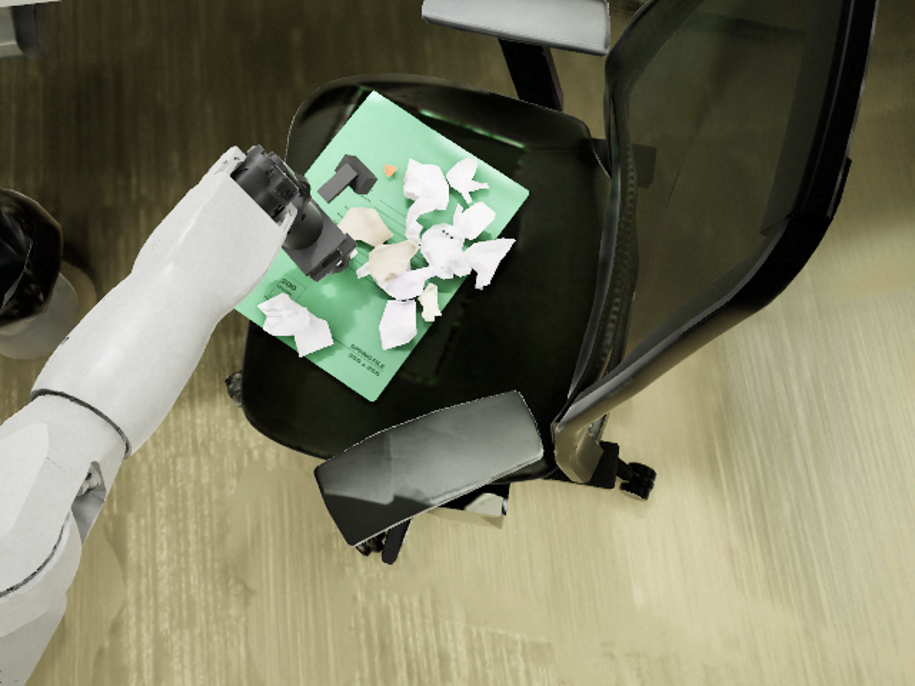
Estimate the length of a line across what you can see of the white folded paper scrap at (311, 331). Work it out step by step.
Real size ≈ 4.4 cm
Edges: (294, 337), (328, 326)
Apparent size = √((328 − 294)² + (337 − 326)²) = 36 px
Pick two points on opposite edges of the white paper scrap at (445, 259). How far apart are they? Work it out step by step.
Real size ≈ 7.4 cm
Edges: (438, 224), (450, 278)
Apparent size = √((450 − 438)² + (278 − 224)²) = 55 px
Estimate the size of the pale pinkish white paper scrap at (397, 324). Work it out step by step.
Real size ≈ 5.7 cm
Edges: (397, 301), (397, 345)
Apparent size = 345 − 301 = 44 px
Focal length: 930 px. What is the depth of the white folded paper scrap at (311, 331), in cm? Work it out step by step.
Distance = focal length × real size / apparent size = 930 × 4.4 / 36 = 113.7 cm
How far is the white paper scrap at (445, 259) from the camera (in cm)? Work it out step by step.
Distance = focal length × real size / apparent size = 930 × 7.4 / 55 = 125.1 cm
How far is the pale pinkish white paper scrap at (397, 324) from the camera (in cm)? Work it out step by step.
Distance = focal length × real size / apparent size = 930 × 5.7 / 44 = 120.5 cm
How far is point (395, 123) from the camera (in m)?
1.244
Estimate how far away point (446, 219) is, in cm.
120.9
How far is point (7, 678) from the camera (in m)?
1.393
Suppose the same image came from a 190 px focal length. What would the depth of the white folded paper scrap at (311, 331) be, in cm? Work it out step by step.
Distance = focal length × real size / apparent size = 190 × 4.4 / 36 = 23.2 cm
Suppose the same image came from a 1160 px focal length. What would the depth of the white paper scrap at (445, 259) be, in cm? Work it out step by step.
Distance = focal length × real size / apparent size = 1160 × 7.4 / 55 = 156.1 cm
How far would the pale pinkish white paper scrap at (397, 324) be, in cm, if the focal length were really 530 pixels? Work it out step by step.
Distance = focal length × real size / apparent size = 530 × 5.7 / 44 = 68.7 cm
